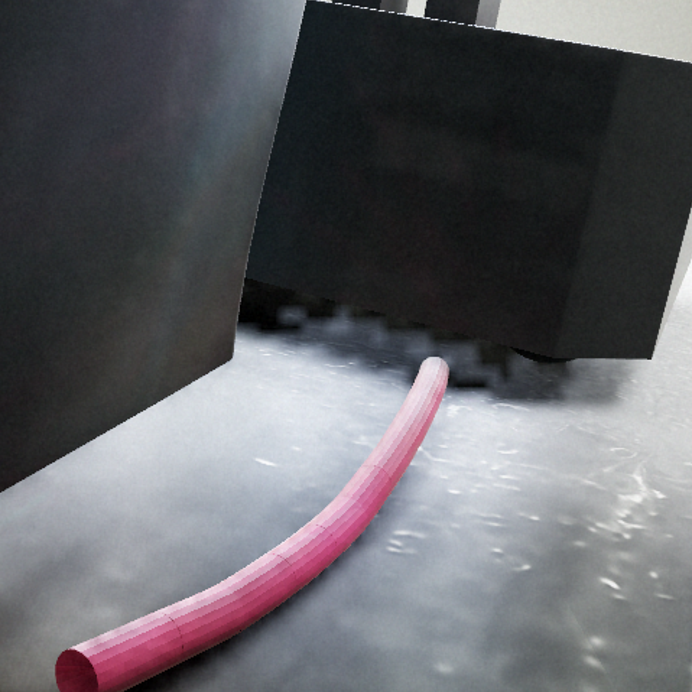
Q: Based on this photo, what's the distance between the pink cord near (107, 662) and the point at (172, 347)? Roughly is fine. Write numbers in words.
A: thirty centimetres
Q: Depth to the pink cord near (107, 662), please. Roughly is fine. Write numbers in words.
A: thirty-four centimetres
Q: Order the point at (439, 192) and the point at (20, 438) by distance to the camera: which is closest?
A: the point at (20, 438)
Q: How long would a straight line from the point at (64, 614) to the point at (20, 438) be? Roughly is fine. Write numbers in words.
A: eleven centimetres
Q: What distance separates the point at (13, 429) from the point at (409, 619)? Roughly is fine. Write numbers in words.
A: twenty centimetres
